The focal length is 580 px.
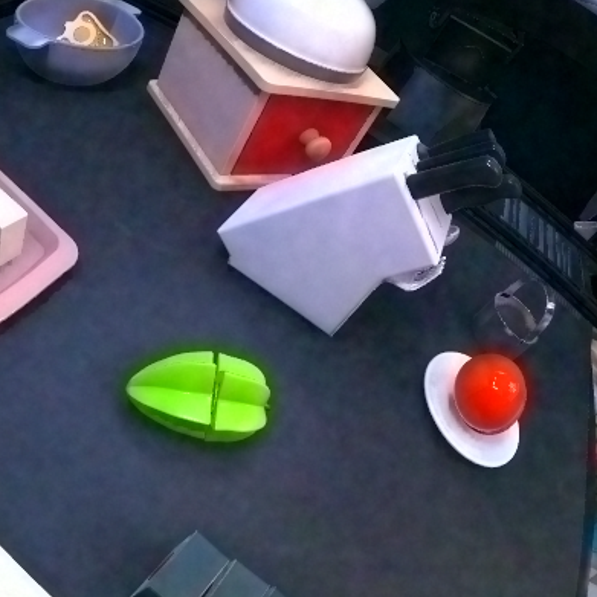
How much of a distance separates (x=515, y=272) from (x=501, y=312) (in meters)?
0.114

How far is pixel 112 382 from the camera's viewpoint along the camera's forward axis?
12.06 inches

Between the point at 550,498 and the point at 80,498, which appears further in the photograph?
the point at 550,498

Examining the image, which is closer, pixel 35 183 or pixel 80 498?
pixel 80 498

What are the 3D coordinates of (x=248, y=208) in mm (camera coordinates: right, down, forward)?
(-35, -63, 401)

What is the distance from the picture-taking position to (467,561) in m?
0.347

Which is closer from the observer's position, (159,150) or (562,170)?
(159,150)

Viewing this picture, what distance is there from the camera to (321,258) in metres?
0.371

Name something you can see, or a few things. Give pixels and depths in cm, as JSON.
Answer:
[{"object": "wooden box", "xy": [248, 106], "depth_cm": 41.2}]

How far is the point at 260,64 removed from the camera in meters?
0.397

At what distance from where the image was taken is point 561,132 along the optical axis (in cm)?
75.5

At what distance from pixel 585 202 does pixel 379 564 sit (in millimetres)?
682

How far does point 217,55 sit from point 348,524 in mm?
355

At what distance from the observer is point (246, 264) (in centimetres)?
39.5

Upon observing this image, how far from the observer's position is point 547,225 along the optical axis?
0.776 m

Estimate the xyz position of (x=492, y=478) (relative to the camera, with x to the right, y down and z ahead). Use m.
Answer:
(0.150, 0.131, 0.406)

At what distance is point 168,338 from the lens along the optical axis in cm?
34.4

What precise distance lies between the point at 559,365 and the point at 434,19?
0.373m
